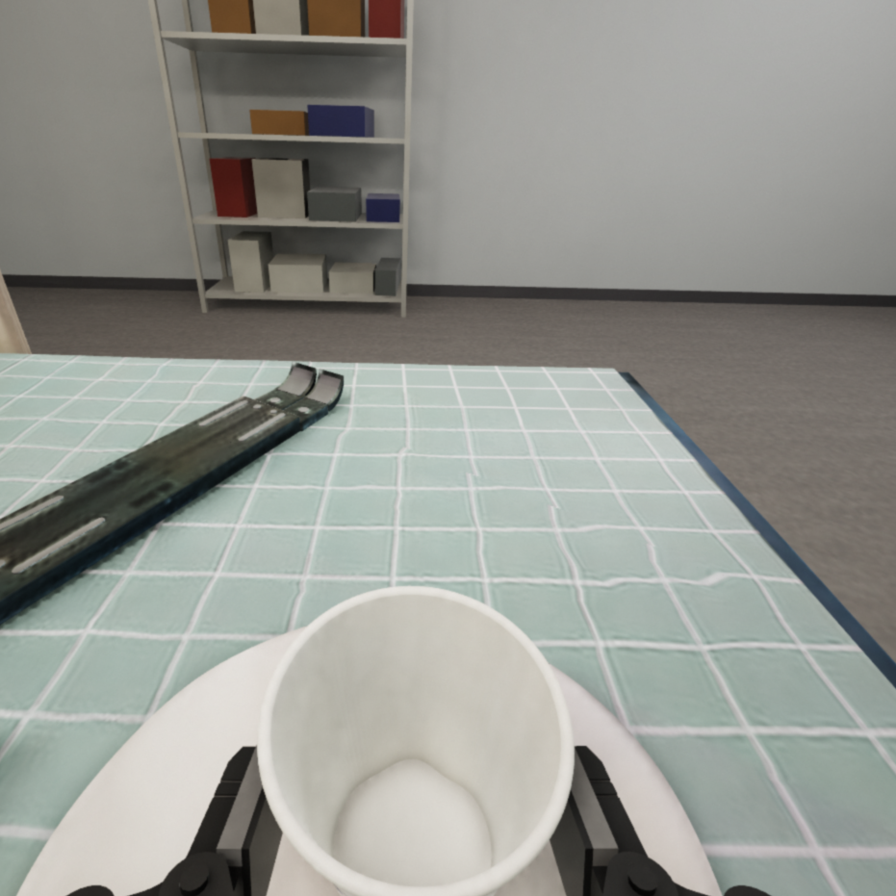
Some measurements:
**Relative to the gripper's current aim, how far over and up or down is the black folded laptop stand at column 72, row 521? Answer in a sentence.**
Along its own axes, the gripper should go toward the black folded laptop stand by 18.4 cm to the left and 1.7 cm up.

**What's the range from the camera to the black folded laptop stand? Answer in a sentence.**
By my estimate, the black folded laptop stand is 27.6 cm from the camera.

